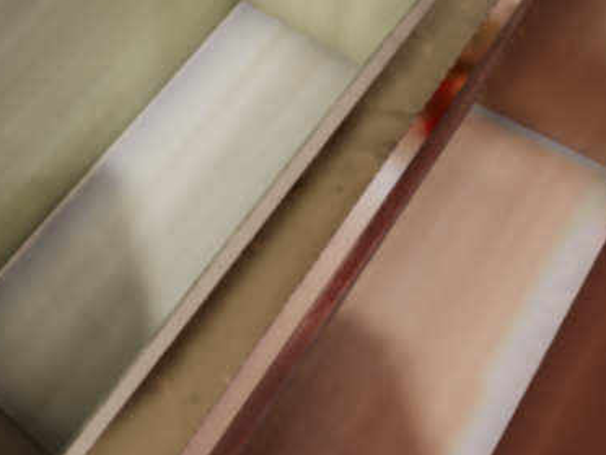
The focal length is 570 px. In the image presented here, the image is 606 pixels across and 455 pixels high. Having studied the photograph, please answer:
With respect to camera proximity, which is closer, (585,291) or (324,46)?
(585,291)

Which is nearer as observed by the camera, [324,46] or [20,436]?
[20,436]

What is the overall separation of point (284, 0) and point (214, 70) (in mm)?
23

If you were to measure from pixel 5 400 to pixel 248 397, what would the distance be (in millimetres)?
77

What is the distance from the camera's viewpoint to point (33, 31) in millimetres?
87

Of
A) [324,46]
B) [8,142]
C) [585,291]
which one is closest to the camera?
[8,142]

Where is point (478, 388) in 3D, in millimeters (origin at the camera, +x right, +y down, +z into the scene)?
(32, 30, 113)

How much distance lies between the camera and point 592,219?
0.126 m

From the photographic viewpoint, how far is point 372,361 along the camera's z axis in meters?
0.114

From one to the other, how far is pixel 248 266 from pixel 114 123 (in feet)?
0.144

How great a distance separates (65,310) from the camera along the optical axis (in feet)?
0.376

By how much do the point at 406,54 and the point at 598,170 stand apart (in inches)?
1.94

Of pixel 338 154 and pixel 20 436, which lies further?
pixel 338 154

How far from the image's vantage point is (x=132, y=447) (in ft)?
0.358

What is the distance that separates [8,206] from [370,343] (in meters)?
0.077

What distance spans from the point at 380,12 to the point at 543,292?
0.213 ft

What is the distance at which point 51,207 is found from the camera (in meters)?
0.120

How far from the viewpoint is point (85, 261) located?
0.118 meters

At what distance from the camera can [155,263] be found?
4.69 inches

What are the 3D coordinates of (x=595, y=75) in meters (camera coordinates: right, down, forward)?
(0.052, -0.028, 0.111)

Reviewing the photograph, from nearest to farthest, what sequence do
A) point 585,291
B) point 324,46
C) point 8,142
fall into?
point 8,142 < point 585,291 < point 324,46

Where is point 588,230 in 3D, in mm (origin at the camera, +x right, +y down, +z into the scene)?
(57, 1, 125)

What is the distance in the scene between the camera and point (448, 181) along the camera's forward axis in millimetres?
128
